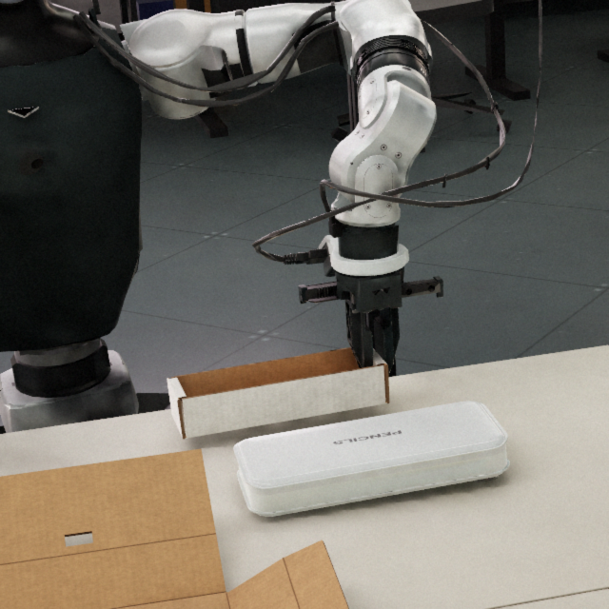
Query: More than 7.4 feet between the camera and the white box located at [301, 463]?
A: No
B: Yes
Result: A
Query: 2 feet: is pixel [410, 151] farther than that from the camera?
A: No
B: Yes
Result: B
Query: The cardboard box located at [265, 390] and pixel [459, 564]: distance? [feet] Round it.
Result: 1 foot.
Query: How far away does the cardboard box located at [265, 390] sit from the point where this was shot?
A: 3 feet
B: 4 feet
Result: B
Query: How far is pixel [148, 421] from me, looking through this camera?
A: 37 feet
B: 4 feet
C: 9 feet
D: 18 feet
Result: B
Query: Work out how far pixel [121, 206] is from the camera's viewpoint.
A: 10 feet
B: 7 feet
C: 3 feet
D: 5 feet
Result: D
Query: What distance separates pixel [459, 564] from the camera?
A: 3 feet
B: 2 feet
C: 8 feet
Result: A
Query: Find the depth of pixel [605, 431].
A: 4 feet
B: 7 feet
C: 2 feet
Result: A
